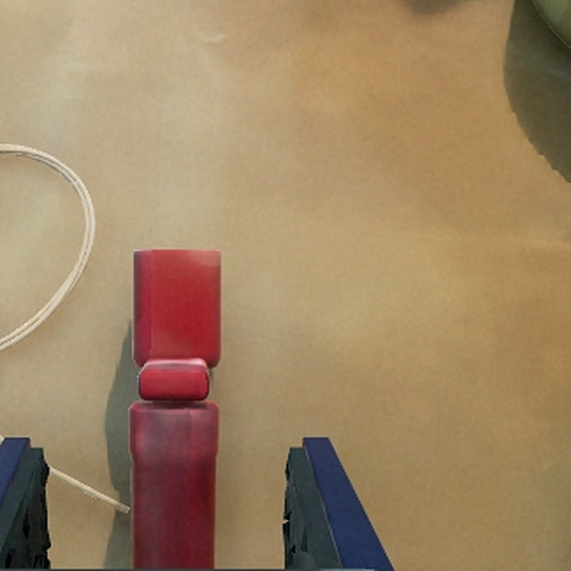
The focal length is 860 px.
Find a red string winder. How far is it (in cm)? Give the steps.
Pixel: (173, 508)
Edge pixels: (128, 408), (219, 410)
Apparent span = √((219 - 128)² + (410 - 408)²) = 91 px
Real span ≈ 1.5 cm
Depth = focal length × real span / apparent span = 860 × 1.5 / 91 = 14.2 cm
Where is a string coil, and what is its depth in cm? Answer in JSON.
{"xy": [25, 332], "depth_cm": 19.0}
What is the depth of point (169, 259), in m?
0.16
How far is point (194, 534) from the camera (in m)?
0.14
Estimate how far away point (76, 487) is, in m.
0.17
